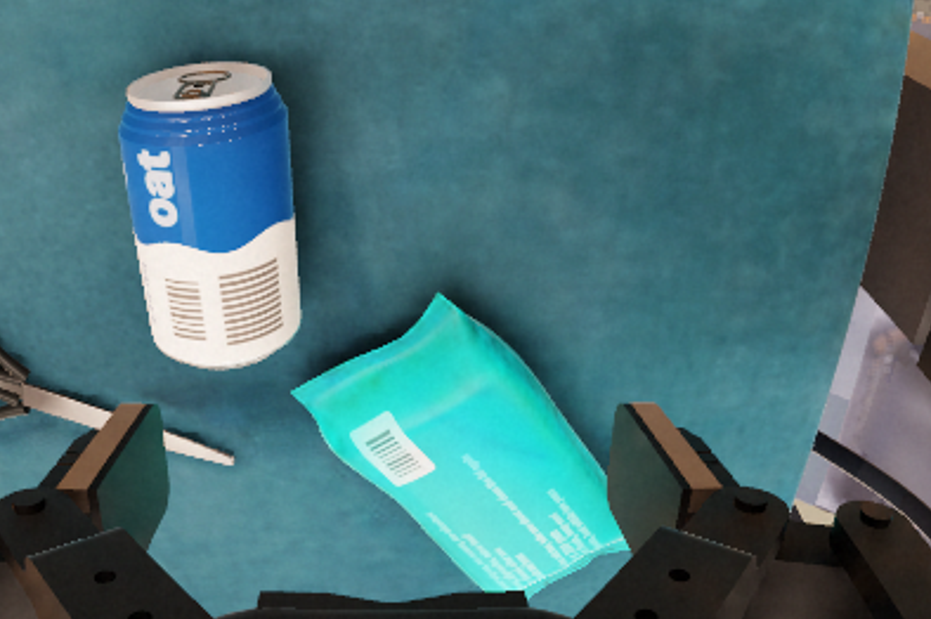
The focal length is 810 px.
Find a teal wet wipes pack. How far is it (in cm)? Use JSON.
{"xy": [450, 461], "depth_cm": 38.5}
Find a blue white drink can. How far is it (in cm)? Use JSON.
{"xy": [232, 303], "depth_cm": 30.6}
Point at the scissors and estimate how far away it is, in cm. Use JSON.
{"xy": [38, 398], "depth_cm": 40.4}
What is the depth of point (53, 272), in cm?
36.8
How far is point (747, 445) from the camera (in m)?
0.438
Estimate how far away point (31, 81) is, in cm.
31.3
